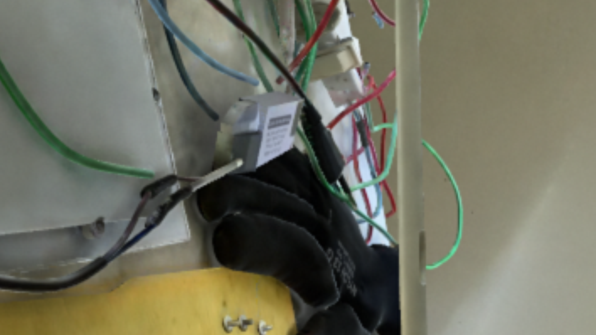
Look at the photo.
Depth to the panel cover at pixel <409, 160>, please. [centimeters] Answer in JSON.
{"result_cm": 11.1}
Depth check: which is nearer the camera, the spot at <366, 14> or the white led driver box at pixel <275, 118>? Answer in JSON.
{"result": "white led driver box at pixel <275, 118>"}
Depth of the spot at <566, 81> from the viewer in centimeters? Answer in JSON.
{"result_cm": 110.6}
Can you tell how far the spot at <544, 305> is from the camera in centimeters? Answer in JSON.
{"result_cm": 110.1}
